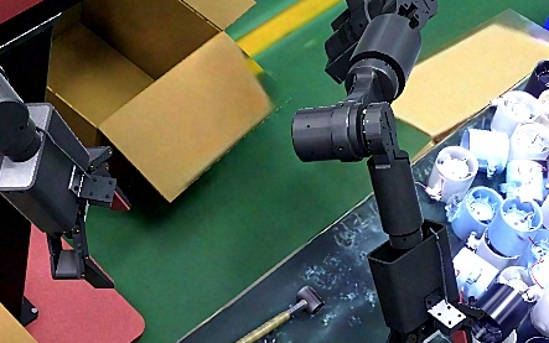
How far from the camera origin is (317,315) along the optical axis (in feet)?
5.885

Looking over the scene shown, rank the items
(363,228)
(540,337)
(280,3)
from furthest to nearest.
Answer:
(280,3) > (363,228) > (540,337)

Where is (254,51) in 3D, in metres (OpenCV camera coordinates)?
(-0.042, -0.253, 3.030)

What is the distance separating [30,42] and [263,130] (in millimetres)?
1060

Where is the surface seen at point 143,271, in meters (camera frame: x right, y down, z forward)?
(-0.242, 0.185, 2.643)

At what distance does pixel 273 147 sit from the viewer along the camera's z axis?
2.882 meters

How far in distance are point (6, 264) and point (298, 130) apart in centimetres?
88.1

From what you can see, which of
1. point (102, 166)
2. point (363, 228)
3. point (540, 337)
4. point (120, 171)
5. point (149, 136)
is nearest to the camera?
point (102, 166)

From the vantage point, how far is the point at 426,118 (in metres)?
2.617

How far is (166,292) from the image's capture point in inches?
103.35

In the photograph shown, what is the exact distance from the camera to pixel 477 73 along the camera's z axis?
2.719 metres

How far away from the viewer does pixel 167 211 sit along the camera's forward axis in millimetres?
2737

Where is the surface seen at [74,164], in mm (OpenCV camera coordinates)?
(-196, -7, 1411)

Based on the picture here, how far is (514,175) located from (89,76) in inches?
47.57

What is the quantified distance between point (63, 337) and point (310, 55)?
901 mm

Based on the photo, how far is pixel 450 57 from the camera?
274.8cm

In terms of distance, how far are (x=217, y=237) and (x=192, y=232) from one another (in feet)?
0.157

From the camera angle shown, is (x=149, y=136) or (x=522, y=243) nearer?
(x=522, y=243)

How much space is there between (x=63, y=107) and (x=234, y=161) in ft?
1.425

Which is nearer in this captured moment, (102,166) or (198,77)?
(102,166)

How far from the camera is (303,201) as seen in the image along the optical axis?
2815 millimetres

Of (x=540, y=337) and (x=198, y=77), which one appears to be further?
(x=198, y=77)

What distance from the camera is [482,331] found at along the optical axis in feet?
5.763
